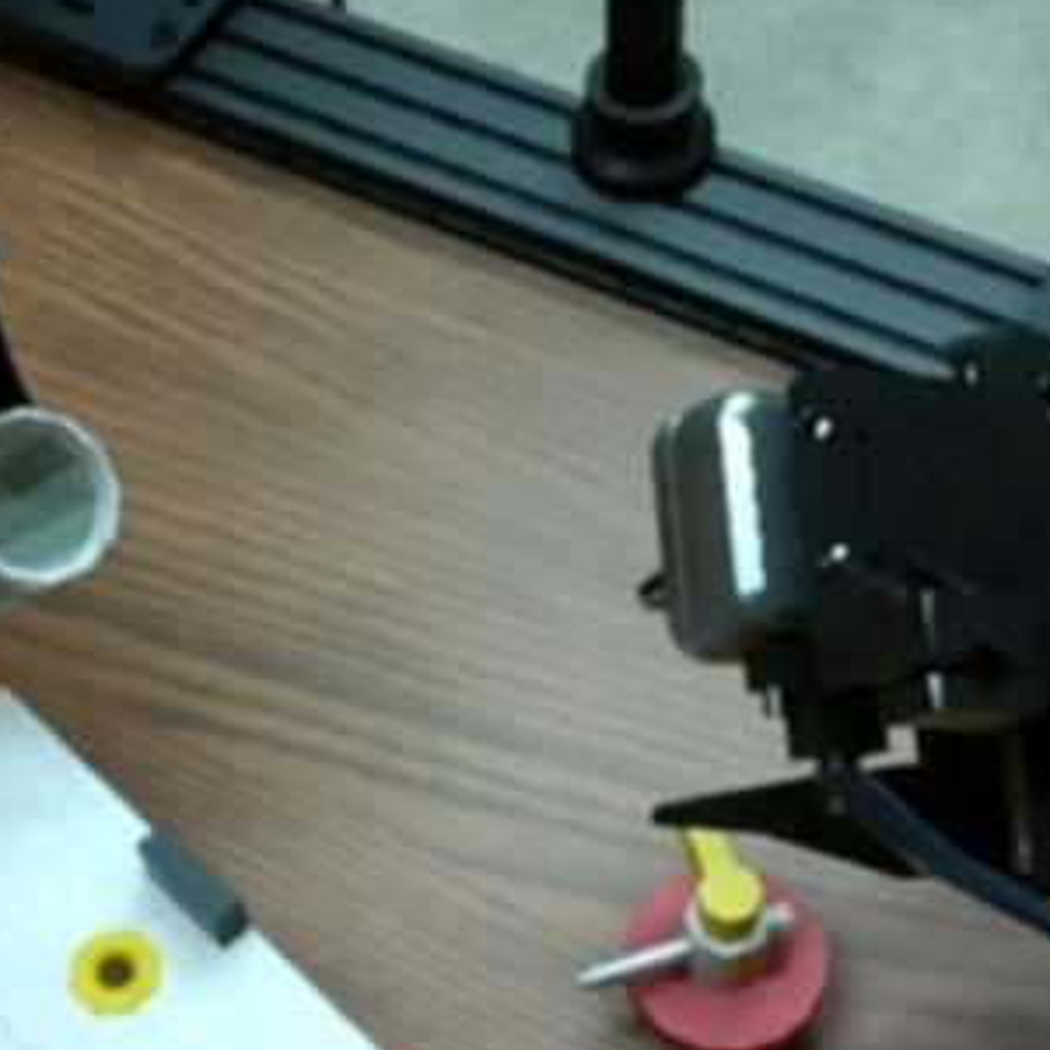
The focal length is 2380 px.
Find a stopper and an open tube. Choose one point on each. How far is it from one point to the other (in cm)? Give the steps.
Stopper: pixel (754, 939), depth ≈ 59.0 cm
Open tube: pixel (75, 519), depth ≈ 54.3 cm
Gap in the image plane ≈ 19.1 cm
Depth gap = 59.0 − 54.3 = 4.7 cm
Straight-line distance = √(gap in the image plane² + depth gap²) = √(19.1² + 4.7²) = 19.7 cm
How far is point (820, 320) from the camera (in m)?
0.737
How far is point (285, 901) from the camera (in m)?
0.656
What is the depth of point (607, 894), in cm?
65.2
